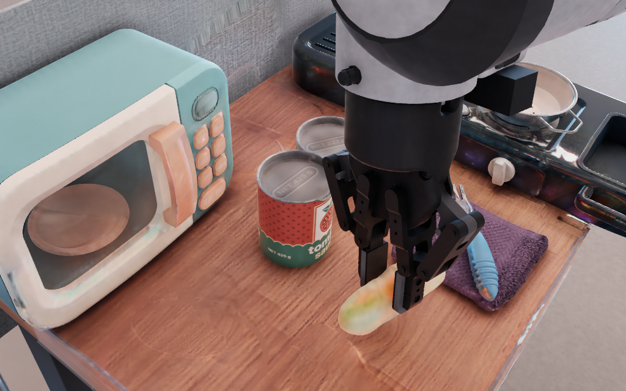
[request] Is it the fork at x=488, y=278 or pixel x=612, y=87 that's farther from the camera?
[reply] pixel x=612, y=87
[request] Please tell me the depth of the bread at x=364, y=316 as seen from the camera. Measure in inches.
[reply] 18.0 inches
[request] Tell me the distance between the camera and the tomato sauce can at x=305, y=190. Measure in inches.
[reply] 20.6 inches
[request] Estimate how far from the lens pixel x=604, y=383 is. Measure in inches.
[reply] 51.0 inches
